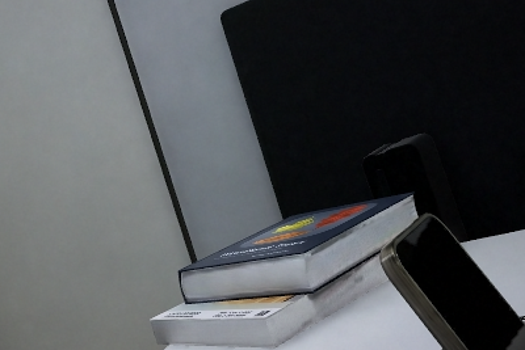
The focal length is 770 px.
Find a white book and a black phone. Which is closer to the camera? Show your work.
White book: pixel (274, 315), depth ≈ 76.6 cm
Black phone: pixel (433, 290), depth ≈ 32.4 cm
Depths: 32.4 < 76.6
Answer: black phone
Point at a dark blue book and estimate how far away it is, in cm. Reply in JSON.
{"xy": [324, 241], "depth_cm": 81.4}
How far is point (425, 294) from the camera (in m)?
0.32
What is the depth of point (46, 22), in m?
1.67
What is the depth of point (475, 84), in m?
1.21
